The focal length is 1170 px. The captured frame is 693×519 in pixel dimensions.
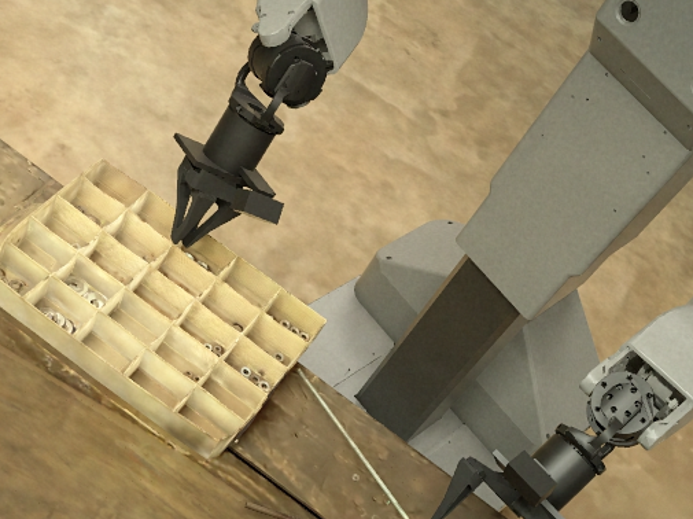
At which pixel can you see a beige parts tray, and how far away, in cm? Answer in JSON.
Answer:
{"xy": [144, 371], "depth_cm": 123.5}

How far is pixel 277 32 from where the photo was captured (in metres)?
1.14

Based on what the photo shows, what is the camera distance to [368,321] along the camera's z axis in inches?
85.54

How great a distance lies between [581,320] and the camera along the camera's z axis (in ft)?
6.89

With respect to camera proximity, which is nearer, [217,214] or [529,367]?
[217,214]

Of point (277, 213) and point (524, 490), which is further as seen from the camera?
point (277, 213)

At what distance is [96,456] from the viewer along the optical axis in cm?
115.9

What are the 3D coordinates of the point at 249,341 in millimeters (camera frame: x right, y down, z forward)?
(-106, 88, 1267)

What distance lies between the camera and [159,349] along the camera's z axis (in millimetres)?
1259

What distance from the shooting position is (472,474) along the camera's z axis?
112.7 cm

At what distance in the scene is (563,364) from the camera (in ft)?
6.75

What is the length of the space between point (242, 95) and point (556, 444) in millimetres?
471

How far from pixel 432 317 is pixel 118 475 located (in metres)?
0.79

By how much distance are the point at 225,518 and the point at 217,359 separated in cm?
16.9

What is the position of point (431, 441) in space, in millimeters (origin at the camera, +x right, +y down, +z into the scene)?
(150, 322, 2069)

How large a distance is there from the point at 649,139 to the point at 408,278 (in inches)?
28.57

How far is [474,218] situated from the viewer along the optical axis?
1.69 metres

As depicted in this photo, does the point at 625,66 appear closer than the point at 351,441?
No
